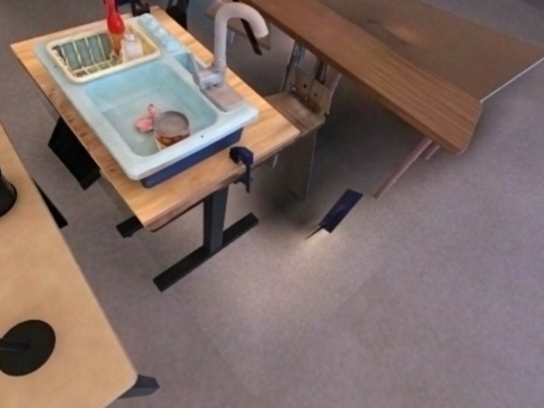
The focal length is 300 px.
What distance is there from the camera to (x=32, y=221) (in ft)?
1.595

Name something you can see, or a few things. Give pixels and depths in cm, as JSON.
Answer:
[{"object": "yellow dish rack", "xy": [153, 50], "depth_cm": 61.3}, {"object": "blue clamp", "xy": [236, 155], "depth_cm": 58.5}, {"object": "light blue toy sink", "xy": [120, 92], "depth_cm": 57.4}, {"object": "gray faucet spout", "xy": [221, 43], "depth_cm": 50.1}, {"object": "red bottle", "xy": [115, 30], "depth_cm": 57.7}]

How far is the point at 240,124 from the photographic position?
55.2 cm

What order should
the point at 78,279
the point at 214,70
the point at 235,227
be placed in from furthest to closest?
the point at 235,227 > the point at 214,70 > the point at 78,279

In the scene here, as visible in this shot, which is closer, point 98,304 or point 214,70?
point 98,304

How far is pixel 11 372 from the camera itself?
37.1 cm

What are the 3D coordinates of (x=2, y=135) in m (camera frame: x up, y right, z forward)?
(0.139, -0.551, 0.558)

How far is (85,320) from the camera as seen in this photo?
43.0 cm

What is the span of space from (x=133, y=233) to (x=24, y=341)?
0.836 meters

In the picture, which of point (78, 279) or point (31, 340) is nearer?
point (31, 340)

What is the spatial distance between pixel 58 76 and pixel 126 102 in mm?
121

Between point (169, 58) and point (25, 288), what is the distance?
1.621 ft

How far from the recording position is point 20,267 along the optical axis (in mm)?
445

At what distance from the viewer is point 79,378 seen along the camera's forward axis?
394 mm

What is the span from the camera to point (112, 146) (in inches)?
18.38

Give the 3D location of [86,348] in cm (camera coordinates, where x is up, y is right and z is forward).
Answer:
(-20.9, -27.4, 41.2)

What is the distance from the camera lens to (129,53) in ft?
1.860

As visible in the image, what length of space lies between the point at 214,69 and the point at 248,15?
0.375 ft
